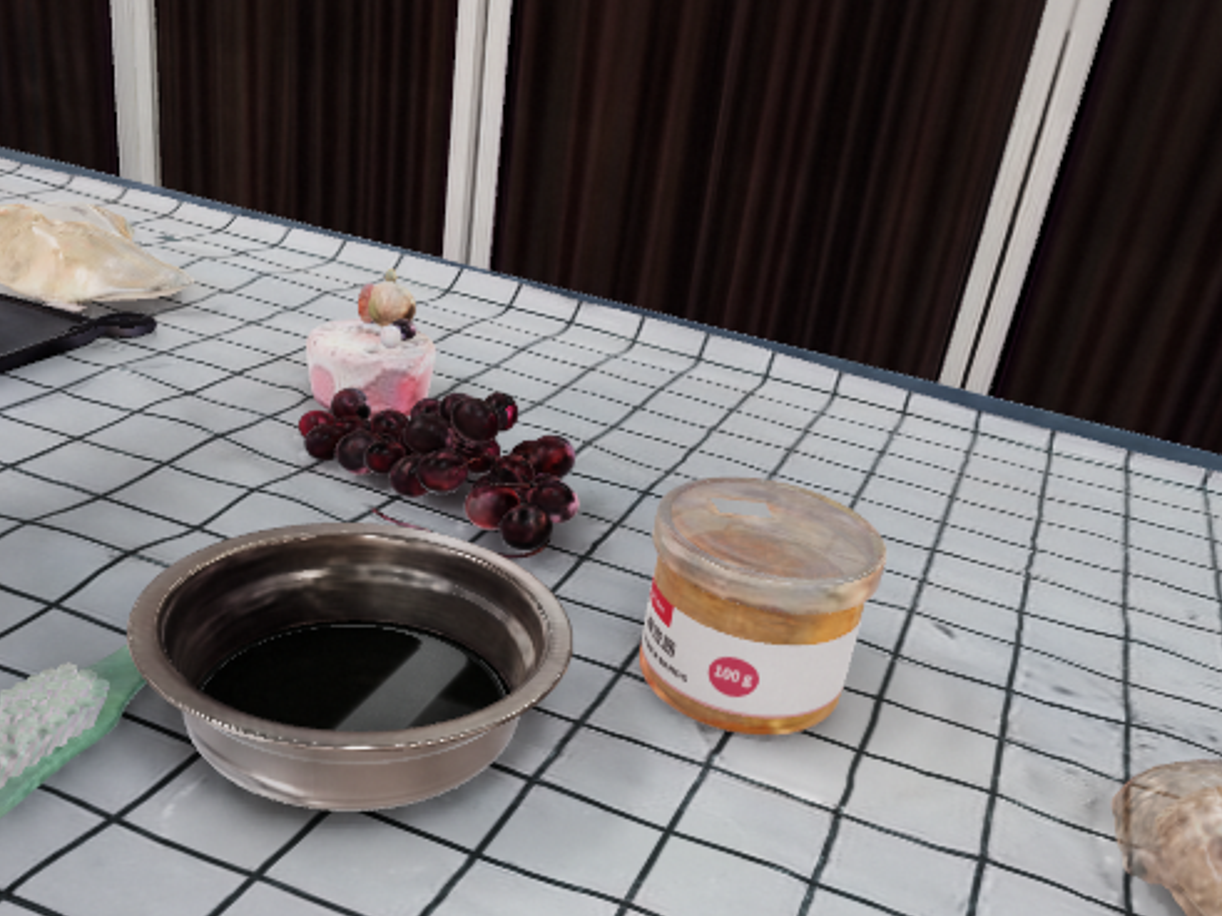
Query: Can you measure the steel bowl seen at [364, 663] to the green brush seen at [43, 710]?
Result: 99 mm
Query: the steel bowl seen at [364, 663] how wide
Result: 123 mm
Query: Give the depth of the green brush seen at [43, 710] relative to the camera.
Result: 345 mm
